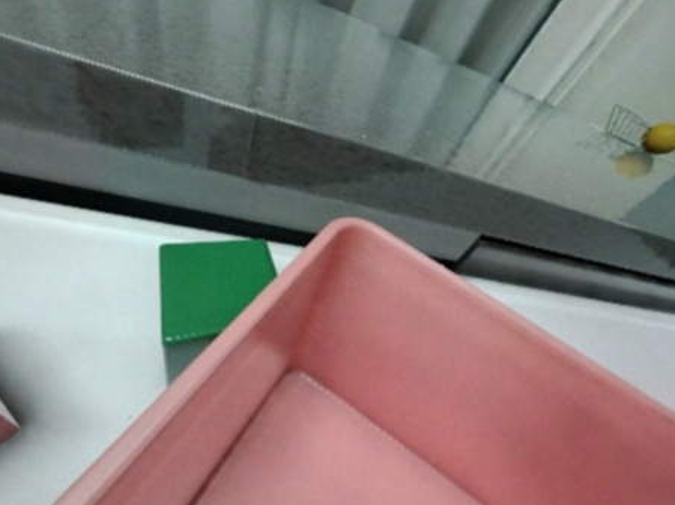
From the camera's viewpoint, the farther of the yellow melon at pixel [671, 140] and the spot at pixel [566, 289] is the yellow melon at pixel [671, 140].
The distance from the camera to the spot at pixel [329, 87] is 8.3 inches.
Between the spot at pixel [332, 484] and the spot at pixel [514, 391], the nearer to the camera turns out to be the spot at pixel [514, 391].
Between the spot at pixel [400, 287] and the spot at pixel [244, 232], the object deeper in the scene is the spot at pixel [244, 232].
Measured point to point, the spot at pixel [566, 289] and the yellow melon at pixel [671, 140] are 29.3 inches apart.
The z-distance from the camera to the spot at pixel [418, 427] is 5.6 inches.
From the spot at pixel [418, 427] to the spot at pixel [244, 232] it is 7.2 inches.
